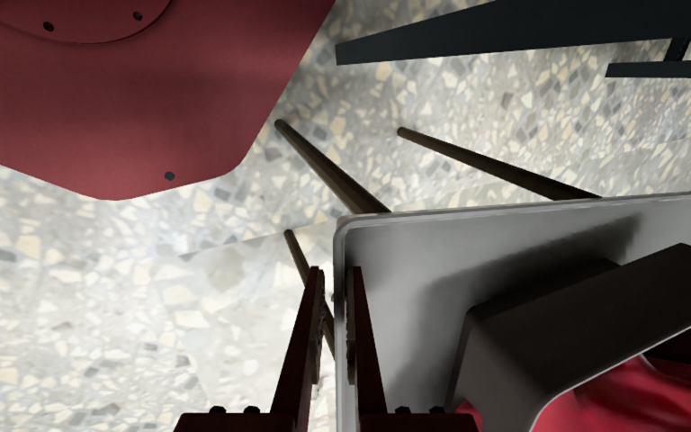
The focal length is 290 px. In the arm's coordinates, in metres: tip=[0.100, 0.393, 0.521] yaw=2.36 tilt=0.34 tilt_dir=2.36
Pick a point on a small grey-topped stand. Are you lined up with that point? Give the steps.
Small grey-topped stand: at (542, 189)
Where the gripper would land: (250, 118)
Offset right in the picture ≈ 0.353 m
Offset up in the picture ≈ -0.055 m
Picture right, in the arm's axes = (cos(yaw), sin(yaw)) = (cos(2.36), sin(2.36)) = (-0.710, 0.704)
Picture up, in the arm's axes = (-sin(yaw), cos(yaw)) = (-0.704, -0.710)
Move = offset right · picture right + offset up · picture up = 0.353 · (-0.710, 0.704) + (-0.055) · (-0.704, -0.710) = (-0.212, 0.288) m
Target = tip + move = (0.100, 0.393) + (-0.212, 0.288) = (-0.112, 0.681) m
Distance to move = √((-0.212)² + 0.288²) = 0.358 m
Lined up (within 0.02 m)? 0.358 ≥ 0.02, so no
